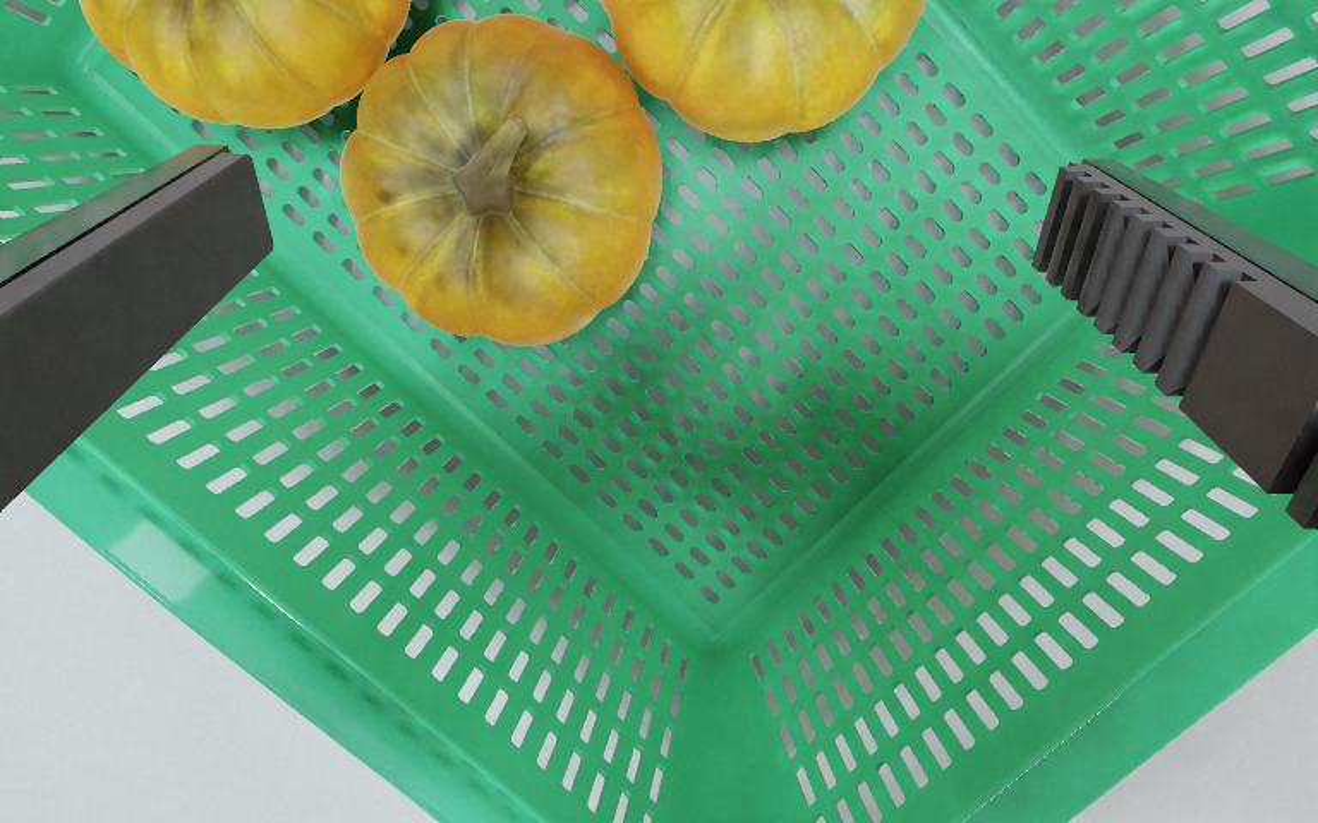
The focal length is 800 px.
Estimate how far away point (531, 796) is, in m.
0.176
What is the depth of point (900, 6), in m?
0.182
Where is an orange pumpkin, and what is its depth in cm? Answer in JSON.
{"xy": [544, 213], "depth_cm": 18.7}
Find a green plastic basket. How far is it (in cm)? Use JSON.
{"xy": [326, 648], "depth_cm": 16.6}
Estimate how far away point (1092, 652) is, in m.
0.172
